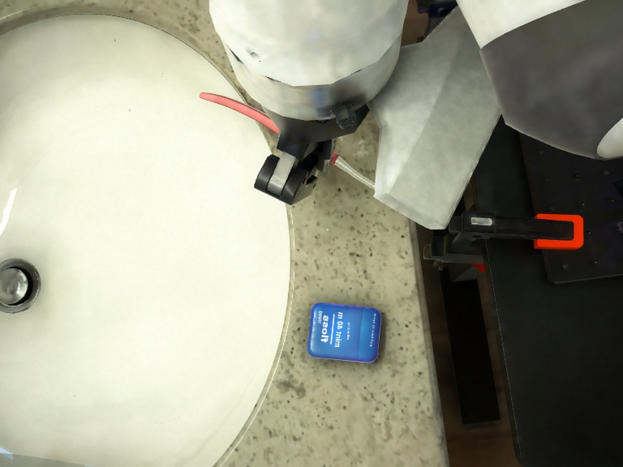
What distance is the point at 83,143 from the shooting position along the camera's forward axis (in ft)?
2.243

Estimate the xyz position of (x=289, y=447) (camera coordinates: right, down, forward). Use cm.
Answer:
(-1.6, 15.7, 50.2)

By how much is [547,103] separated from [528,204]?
0.400 metres

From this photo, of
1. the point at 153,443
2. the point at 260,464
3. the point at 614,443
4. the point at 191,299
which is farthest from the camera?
the point at 191,299

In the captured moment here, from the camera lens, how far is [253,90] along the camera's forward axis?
0.326m

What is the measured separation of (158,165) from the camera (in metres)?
0.670

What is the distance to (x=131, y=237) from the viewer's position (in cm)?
67.0

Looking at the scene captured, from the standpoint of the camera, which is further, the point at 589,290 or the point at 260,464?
the point at 589,290

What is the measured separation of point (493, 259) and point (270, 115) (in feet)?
0.948

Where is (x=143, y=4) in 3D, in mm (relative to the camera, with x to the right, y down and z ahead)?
(-140, -192, 573)

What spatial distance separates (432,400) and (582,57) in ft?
1.150

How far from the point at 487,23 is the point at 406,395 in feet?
1.094

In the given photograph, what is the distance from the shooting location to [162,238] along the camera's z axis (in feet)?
2.179

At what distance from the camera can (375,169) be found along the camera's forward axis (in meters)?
0.538

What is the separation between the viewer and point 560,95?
0.211 meters

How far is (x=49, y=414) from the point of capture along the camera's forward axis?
637 mm

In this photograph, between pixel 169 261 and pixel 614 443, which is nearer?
pixel 614 443
